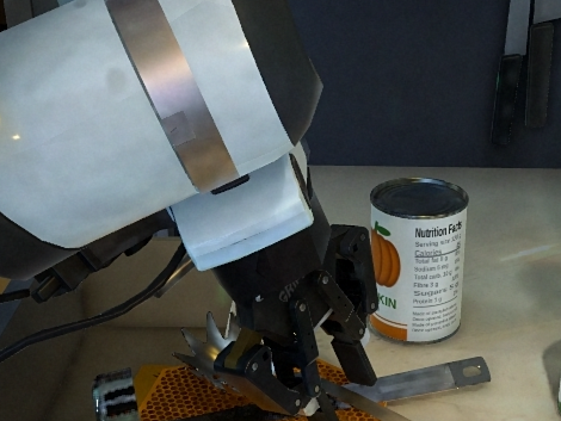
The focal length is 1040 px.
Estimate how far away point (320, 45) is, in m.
1.09
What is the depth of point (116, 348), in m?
1.16
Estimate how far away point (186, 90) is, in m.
0.41
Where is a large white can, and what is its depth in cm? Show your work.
Position in the image: (413, 258)
Edge pixels: (418, 344), (419, 177)
Size in the image = √((419 - 418)² + (344 - 177)²) = 167 px
Real size ≈ 13.4 cm
Depth = focal length × real size / size in the image = 1040 × 13.4 / 167 = 83.4 cm
